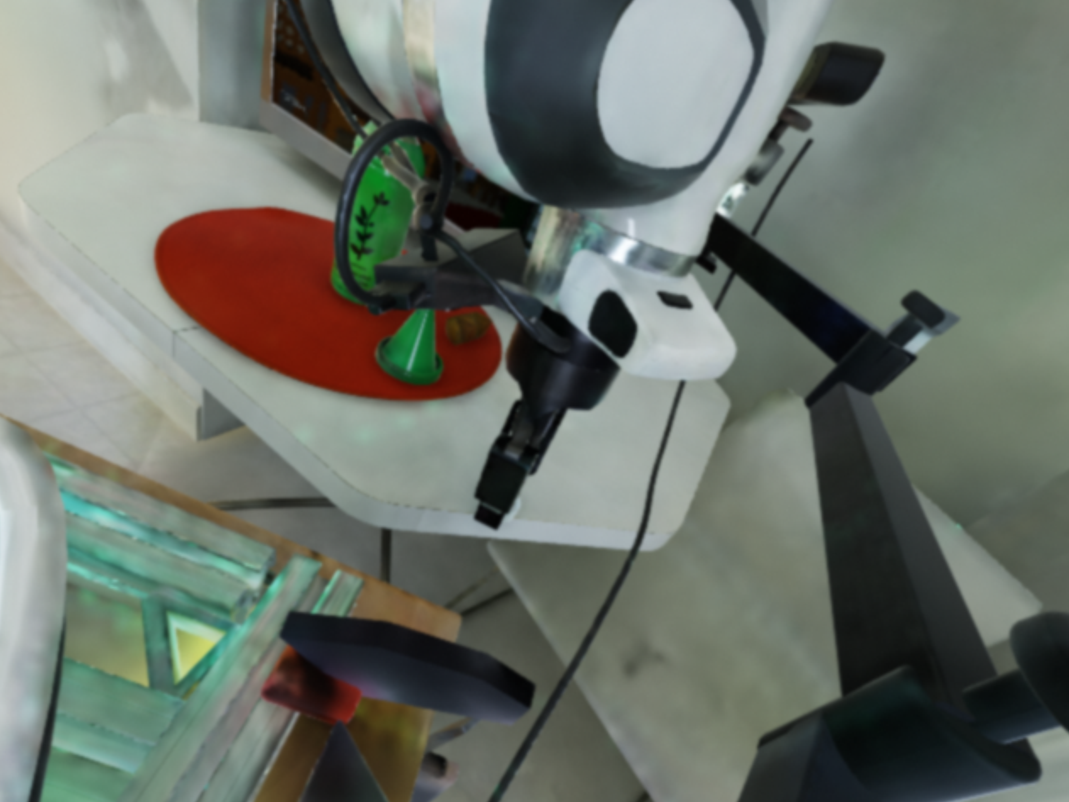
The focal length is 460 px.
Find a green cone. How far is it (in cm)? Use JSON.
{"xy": [417, 333], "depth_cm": 44.3}
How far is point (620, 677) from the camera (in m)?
0.655
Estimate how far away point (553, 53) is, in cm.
12.1
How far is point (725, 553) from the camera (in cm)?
87.4
